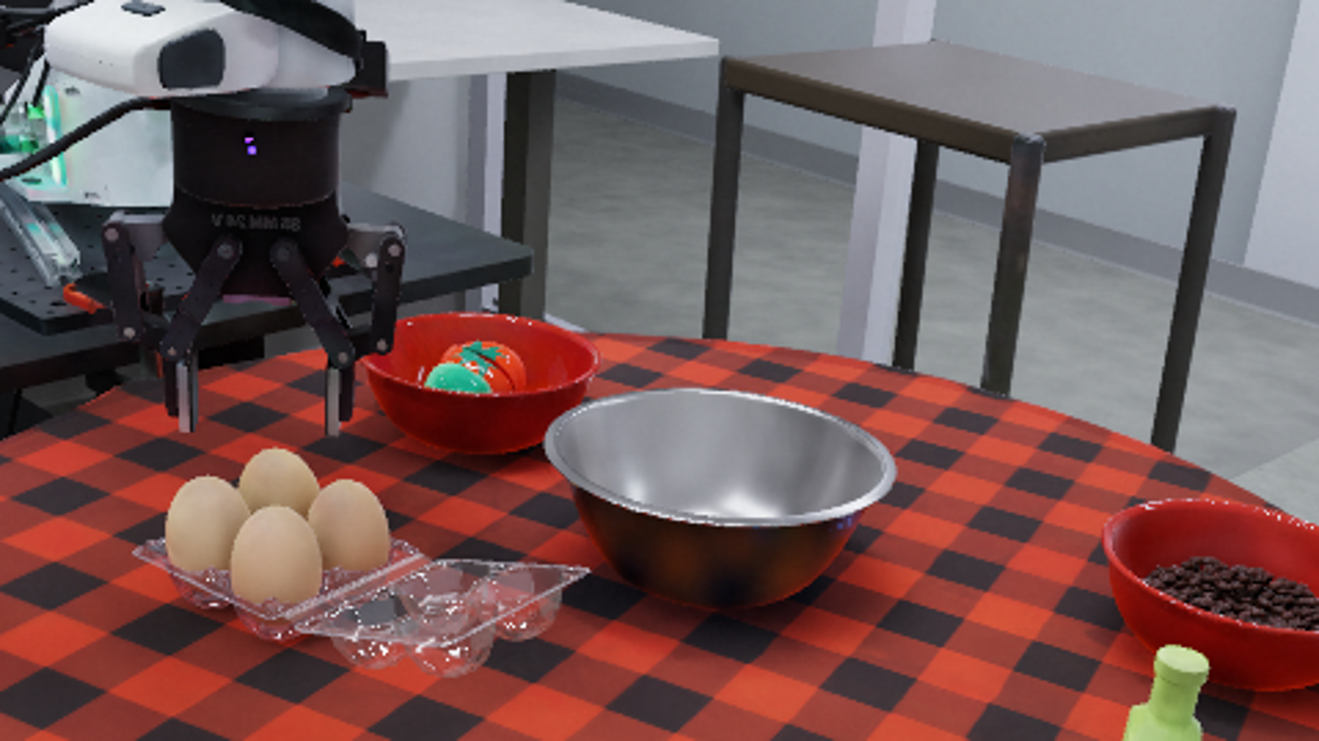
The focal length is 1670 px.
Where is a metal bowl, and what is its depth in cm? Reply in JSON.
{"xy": [692, 522], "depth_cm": 85.4}
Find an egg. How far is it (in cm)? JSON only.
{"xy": [290, 555], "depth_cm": 82.8}
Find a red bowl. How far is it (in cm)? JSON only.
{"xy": [1124, 541], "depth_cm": 96.4}
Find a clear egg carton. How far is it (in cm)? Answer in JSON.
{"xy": [483, 599], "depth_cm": 83.4}
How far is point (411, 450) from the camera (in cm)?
109.2
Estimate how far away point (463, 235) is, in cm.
149.5
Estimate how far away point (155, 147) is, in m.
1.292
